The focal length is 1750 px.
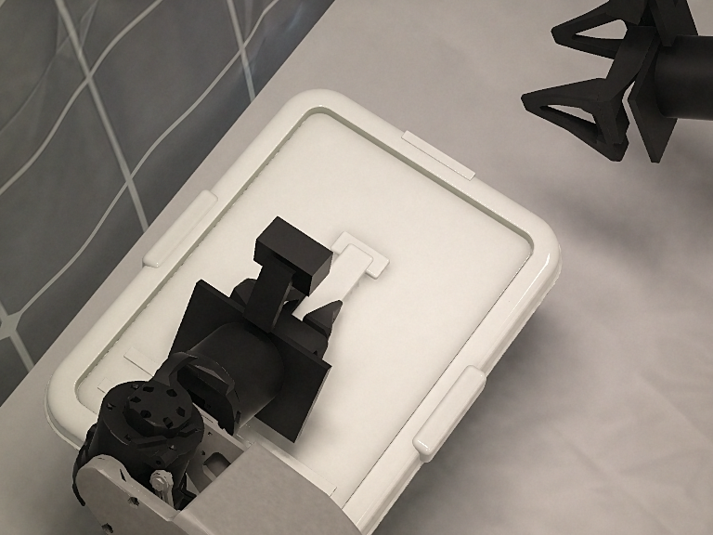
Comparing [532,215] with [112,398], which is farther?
[532,215]

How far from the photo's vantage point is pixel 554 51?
5.024 ft

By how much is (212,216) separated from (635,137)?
0.443m

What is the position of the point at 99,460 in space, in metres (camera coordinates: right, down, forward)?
(-0.144, 0.108, 0.987)

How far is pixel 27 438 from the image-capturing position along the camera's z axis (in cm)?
137.9

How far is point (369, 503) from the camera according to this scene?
1135 mm

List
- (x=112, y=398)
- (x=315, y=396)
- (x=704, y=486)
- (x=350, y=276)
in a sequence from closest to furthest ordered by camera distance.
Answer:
(x=112, y=398)
(x=315, y=396)
(x=350, y=276)
(x=704, y=486)

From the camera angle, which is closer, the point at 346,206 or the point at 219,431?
the point at 219,431

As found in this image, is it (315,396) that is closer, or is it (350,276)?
(315,396)

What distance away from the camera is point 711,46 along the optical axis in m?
1.170

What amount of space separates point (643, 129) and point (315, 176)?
0.234 meters

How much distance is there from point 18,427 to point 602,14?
555 millimetres

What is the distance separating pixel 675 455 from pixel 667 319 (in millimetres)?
115

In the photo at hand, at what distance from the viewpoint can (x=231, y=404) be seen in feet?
3.438

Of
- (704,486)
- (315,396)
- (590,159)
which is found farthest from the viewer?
(590,159)

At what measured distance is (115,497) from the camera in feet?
3.214

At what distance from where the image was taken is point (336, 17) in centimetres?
154.2

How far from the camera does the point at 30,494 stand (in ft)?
4.465

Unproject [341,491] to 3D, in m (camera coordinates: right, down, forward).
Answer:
(-0.010, 0.146, 1.144)

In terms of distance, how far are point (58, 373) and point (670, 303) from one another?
1.740 ft

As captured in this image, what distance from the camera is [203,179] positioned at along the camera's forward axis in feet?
4.840

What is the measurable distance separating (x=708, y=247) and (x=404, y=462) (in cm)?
42.8

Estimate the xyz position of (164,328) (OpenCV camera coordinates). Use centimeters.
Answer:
(-13.0, 4.1, 119.0)
